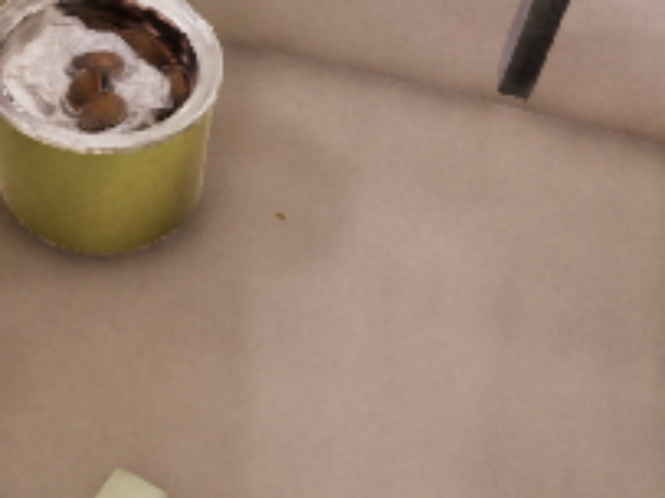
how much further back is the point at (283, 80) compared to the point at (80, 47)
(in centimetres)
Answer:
7.2
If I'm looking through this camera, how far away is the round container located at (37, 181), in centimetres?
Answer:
36.5
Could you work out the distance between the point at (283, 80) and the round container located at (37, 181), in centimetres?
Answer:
13.8
